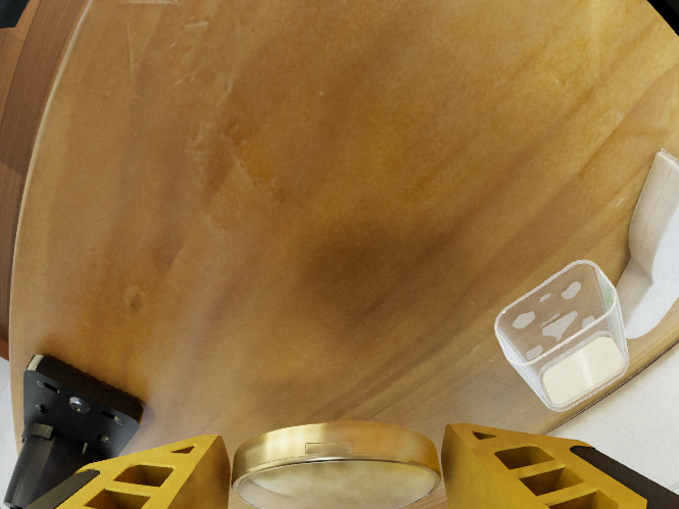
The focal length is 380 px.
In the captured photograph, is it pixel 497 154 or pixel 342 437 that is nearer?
pixel 342 437

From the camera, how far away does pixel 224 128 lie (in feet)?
0.317

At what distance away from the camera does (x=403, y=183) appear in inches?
4.33

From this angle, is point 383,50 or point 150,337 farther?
point 150,337

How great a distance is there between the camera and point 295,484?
0.071 meters

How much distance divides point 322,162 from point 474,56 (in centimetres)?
5.3

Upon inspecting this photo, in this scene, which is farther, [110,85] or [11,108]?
[11,108]

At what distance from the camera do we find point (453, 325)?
0.148 m

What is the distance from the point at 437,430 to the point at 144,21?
0.778 ft

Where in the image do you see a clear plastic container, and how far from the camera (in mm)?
(565, 367), 123 mm

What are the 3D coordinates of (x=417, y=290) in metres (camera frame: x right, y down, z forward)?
(0.028, 0.013, 0.135)

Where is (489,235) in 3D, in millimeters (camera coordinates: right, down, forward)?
(52, -7, 123)

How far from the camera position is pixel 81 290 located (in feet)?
0.411

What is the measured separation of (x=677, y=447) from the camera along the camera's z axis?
0.450 feet

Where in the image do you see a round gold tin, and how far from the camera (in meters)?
(276, 471), 0.069 meters

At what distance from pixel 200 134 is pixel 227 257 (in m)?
0.043

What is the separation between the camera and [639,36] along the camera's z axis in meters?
0.079

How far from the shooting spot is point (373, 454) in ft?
0.223

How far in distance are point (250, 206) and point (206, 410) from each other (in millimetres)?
124
